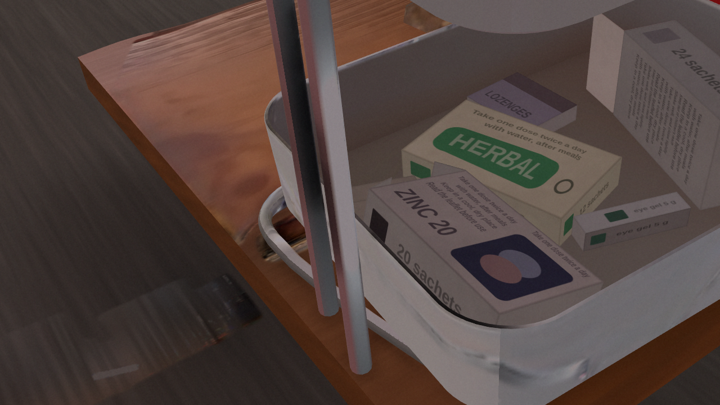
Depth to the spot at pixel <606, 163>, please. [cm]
64.2cm.
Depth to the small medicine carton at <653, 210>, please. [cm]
61.1cm.
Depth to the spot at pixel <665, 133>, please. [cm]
65.9cm.
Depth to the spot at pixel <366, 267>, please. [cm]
56.0cm.
